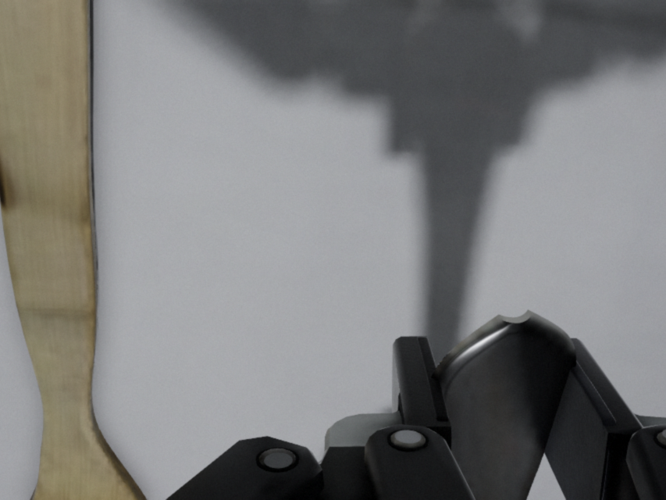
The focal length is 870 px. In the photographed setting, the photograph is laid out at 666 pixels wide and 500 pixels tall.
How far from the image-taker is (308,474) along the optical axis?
0.11m

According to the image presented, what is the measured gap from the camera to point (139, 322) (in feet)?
0.84

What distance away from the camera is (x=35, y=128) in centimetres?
19.7

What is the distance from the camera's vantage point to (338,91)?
20.9 centimetres

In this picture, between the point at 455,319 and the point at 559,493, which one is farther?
the point at 559,493

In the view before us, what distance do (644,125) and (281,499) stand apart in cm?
15.7

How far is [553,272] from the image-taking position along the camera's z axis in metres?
0.26

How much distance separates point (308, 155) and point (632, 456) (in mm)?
122

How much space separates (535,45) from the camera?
0.20 meters

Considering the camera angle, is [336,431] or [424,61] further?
[424,61]

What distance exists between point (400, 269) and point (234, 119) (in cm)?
6.9

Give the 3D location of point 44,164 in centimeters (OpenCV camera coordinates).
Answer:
(-6.9, -2.0, 20.5)

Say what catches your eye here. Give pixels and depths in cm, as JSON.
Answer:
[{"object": "wooden utensil", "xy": [47, 255], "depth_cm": 22.5}]

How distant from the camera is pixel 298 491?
0.11m

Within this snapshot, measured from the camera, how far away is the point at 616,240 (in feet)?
0.82

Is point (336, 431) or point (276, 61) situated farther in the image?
point (276, 61)

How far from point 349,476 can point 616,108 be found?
0.14 metres

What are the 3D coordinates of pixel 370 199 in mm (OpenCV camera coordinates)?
(10, -13, 232)
